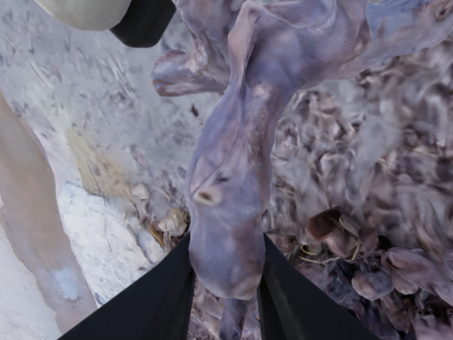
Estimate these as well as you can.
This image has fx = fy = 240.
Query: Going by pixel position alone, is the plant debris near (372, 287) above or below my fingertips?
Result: below
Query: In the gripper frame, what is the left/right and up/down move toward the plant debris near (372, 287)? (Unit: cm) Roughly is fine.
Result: right by 20, then down by 22
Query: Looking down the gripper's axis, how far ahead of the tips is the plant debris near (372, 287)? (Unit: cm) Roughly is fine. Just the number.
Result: 14
